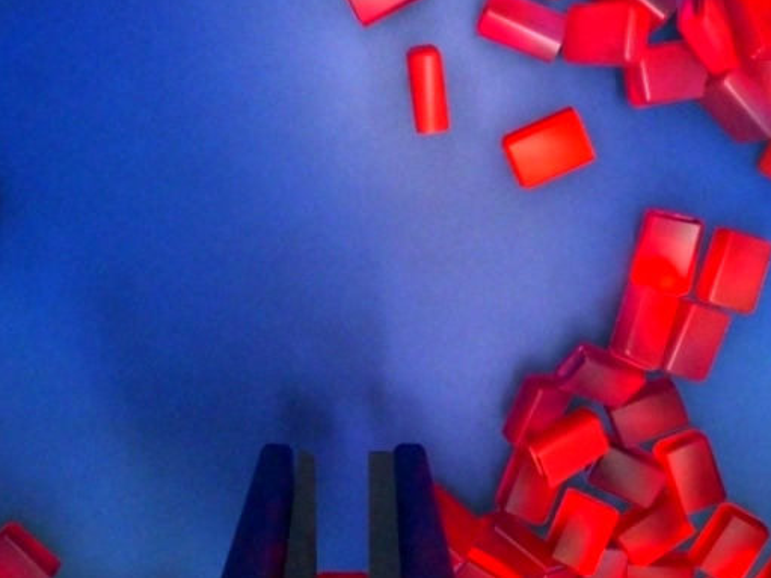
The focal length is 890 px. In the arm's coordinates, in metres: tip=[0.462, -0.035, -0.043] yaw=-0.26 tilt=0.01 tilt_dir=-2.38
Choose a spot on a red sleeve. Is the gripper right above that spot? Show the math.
Red sleeve: at (574, 447)
Spot straight below the gripper: (348, 408)
Gap right in the picture ≈ 0.033 m
Gap up in the picture ≈ -0.001 m
Picture right, in the arm's axes = (cos(yaw), sin(yaw)) = (cos(-0.26), sin(-0.26)) = (0.966, -0.257)
Picture up, in the arm's axes = (-sin(yaw), cos(yaw)) = (0.257, 0.966)
Move = gap right × picture right + gap up × picture up = 0.033 × (0.966, -0.257) + (-0.001) × (0.257, 0.966) = (0.032, -0.009) m
Target = tip + move = (0.462, -0.035) + (0.032, -0.009) = (0.494, -0.044) m
Distance to move = √(0.032² + (-0.009)²) = 0.033 m
Lined up (within 0.02 m)? 0.033 ≥ 0.02, so no
